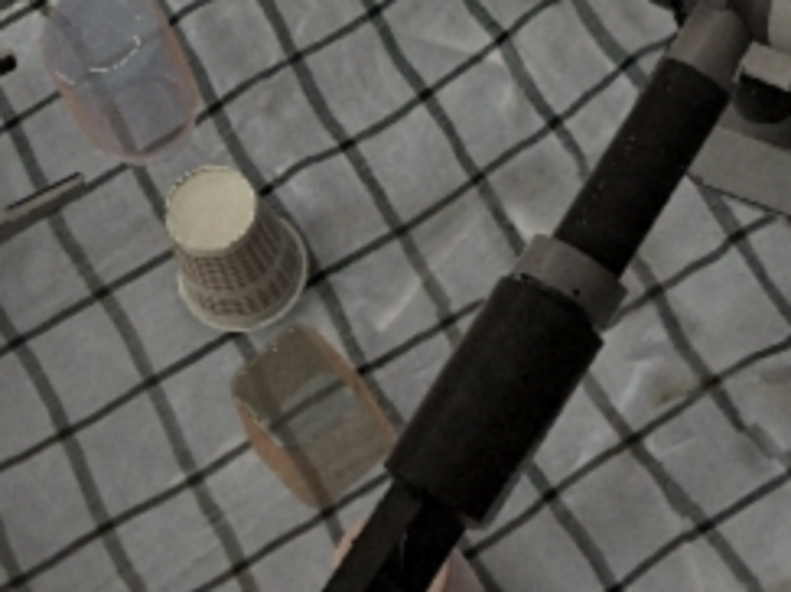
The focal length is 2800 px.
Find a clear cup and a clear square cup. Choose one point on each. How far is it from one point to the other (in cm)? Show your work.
Clear cup: at (109, 66), depth ≈ 150.4 cm
Clear square cup: at (310, 391), depth ≈ 144.6 cm
Difference across the image ≈ 20.2 cm
Depth difference = 150.4 - 144.6 = 5.8 cm
Distance = √(difference across the image² + depth difference²) = √(20.2² + 5.8²) = 21.0 cm
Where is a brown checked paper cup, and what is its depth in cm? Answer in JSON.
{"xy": [249, 245], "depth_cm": 149.4}
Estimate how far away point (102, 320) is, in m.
1.576
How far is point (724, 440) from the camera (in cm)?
150.8
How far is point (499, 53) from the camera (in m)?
1.622
